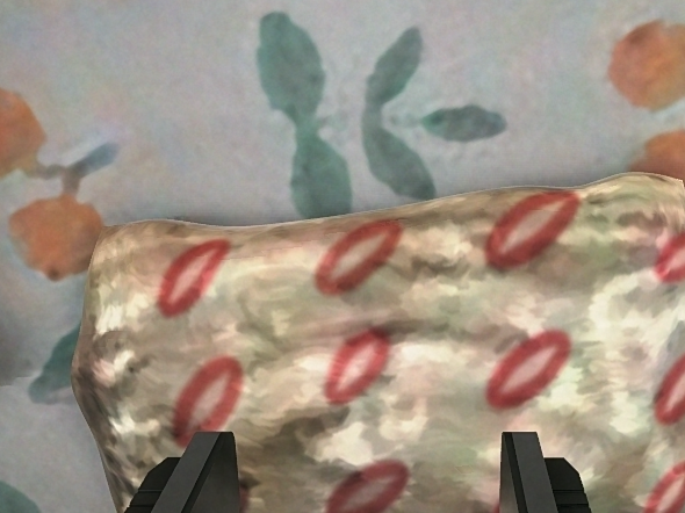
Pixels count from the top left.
1. By how much, and which way, is the surface at (610, 385) off to the side of the gripper? Spell it out.
Five centimetres to the right.
2. Measure the sideways offset of the surface at (637, 331) from the jaws. Spell it out.
Six centimetres to the right.
3. How long is a straight line from the fingertips to the surface at (372, 28)? Spell it out.
Ten centimetres.
4. In the wrist cam view, is the surface at (637, 331) up or down from where the gripper points, and by how much? Spell it out.
Two centimetres up.
